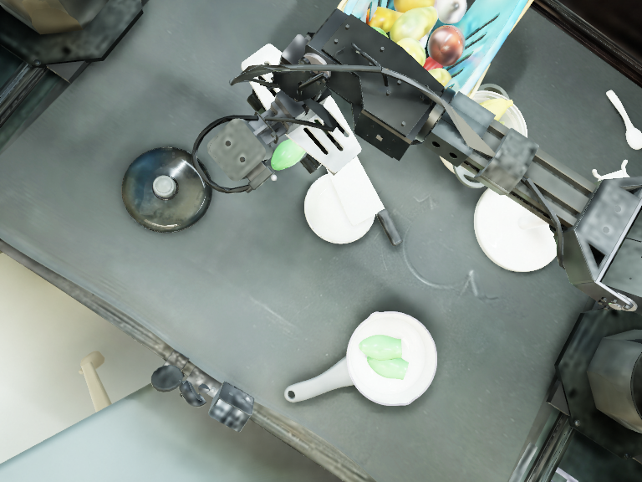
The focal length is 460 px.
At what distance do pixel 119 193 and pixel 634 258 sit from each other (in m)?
0.567

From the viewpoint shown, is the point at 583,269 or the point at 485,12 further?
the point at 485,12

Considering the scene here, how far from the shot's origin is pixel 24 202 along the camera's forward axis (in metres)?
0.582

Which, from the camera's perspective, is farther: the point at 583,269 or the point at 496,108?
the point at 496,108

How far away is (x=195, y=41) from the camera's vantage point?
0.638 m

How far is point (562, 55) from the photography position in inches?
28.41

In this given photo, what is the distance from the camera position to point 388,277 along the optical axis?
64.0 cm

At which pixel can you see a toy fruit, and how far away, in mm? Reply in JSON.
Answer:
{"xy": [451, 47], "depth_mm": 631}

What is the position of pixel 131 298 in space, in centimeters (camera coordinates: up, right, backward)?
(-7.3, -24.2, -58.8)

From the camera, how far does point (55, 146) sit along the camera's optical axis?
0.595m

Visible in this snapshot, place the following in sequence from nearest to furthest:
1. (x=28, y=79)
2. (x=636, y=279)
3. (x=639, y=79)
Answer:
(x=636, y=279) < (x=28, y=79) < (x=639, y=79)

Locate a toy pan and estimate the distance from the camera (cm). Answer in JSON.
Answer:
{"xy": [365, 377], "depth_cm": 61.4}

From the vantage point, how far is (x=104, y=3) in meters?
0.597

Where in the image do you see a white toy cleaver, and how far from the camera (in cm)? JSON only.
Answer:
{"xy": [350, 185], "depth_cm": 63.0}

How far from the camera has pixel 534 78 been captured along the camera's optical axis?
710 millimetres

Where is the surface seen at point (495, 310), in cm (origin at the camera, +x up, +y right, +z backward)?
(-9.9, 24.9, -65.8)

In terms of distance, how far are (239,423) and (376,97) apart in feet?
1.328

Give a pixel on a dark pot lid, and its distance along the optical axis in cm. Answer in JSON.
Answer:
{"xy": [155, 199], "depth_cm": 59.0}

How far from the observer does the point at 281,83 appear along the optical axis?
0.414m

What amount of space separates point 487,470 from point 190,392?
1.362 feet

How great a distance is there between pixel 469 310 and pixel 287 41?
1.518ft
